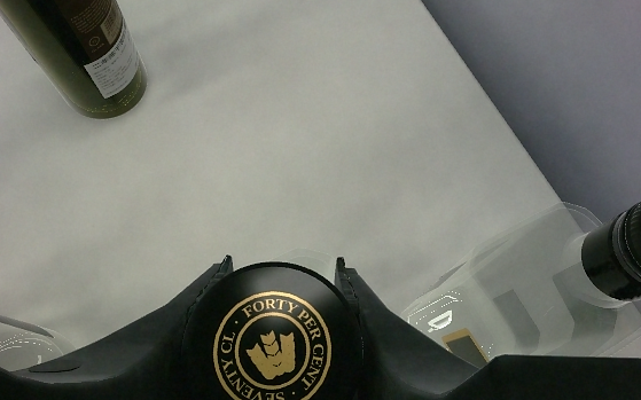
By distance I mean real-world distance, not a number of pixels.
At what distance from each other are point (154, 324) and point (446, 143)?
0.409m

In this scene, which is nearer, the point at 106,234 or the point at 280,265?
the point at 280,265

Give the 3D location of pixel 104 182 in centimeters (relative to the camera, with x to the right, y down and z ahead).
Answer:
(-18.1, -1.4, 44.3)

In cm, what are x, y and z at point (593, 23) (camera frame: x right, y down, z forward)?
(20.3, -13.1, 40.1)

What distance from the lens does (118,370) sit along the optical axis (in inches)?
2.75

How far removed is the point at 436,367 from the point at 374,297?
4.0 centimetres

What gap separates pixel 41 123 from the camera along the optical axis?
18.07 inches

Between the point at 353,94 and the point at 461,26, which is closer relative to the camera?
the point at 353,94

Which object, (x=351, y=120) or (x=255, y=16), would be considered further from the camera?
(x=255, y=16)

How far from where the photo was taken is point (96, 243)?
42.4cm

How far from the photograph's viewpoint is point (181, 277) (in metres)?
0.418

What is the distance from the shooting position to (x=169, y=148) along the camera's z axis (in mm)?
457

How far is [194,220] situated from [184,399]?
1.155 ft

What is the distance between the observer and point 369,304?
4.38 inches

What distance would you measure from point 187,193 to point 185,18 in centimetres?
17.8

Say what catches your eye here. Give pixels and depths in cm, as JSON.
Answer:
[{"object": "green wine bottle", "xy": [80, 22], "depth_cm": 35.3}]

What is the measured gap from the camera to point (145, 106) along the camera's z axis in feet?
1.543

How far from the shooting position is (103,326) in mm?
401
